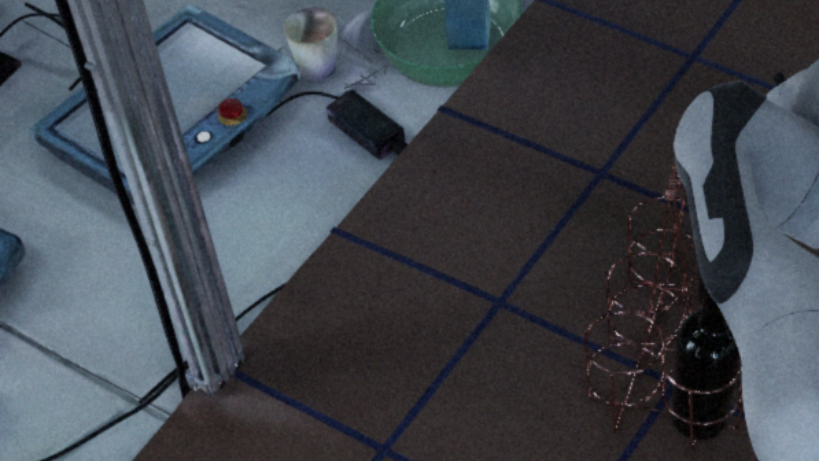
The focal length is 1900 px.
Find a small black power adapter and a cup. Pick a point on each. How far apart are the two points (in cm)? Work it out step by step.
Small black power adapter: at (360, 113), depth ≈ 254.1 cm
Cup: at (313, 39), depth ≈ 262.8 cm
Difference across the image ≈ 13.4 cm
Depth difference = 262.8 - 254.1 = 8.7 cm
Straight-line distance = √(difference across the image² + depth difference²) = √(13.4² + 8.7²) = 16.0 cm
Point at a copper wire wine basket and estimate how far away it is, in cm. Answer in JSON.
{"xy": [666, 287], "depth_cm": 218.4}
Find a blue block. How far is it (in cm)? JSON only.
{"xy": [469, 11], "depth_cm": 260.0}
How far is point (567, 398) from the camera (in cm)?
216.8
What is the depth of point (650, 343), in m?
2.135
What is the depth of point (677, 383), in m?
2.030
